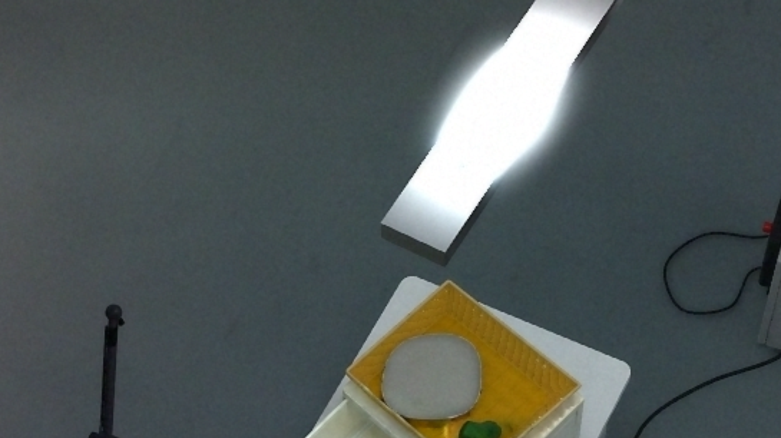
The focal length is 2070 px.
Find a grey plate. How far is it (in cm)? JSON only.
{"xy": [420, 370], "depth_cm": 452.3}
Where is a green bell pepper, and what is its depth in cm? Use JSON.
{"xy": [479, 435], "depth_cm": 435.6}
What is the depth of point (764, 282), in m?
5.689
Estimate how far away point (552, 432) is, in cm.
447.2
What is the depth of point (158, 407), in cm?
574.9
